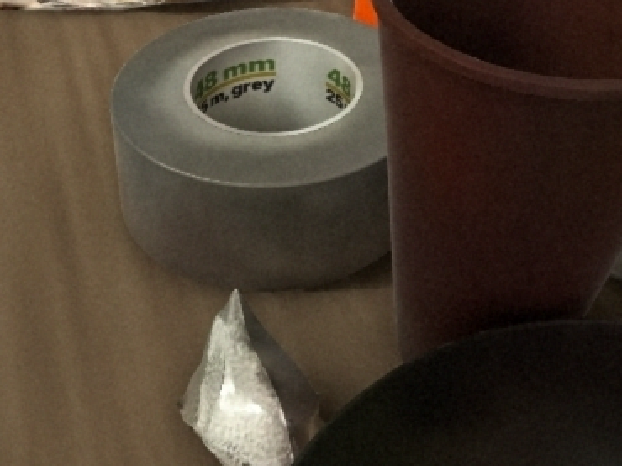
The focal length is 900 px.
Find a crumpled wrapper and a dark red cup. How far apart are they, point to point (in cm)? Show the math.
Crumpled wrapper: pixel (259, 377), depth ≈ 23.1 cm
Dark red cup: pixel (582, 61), depth ≈ 26.6 cm
Difference in the image plane ≈ 12.3 cm
Depth difference = 26.6 - 23.1 = 3.5 cm
Total distance = √(difference in the image plane² + depth difference²) = √(12.3² + 3.5²) = 12.8 cm
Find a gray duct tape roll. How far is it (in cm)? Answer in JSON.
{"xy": [295, 106], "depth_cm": 36.9}
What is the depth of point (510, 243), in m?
0.216
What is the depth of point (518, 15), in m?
0.266
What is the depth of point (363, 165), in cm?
29.2
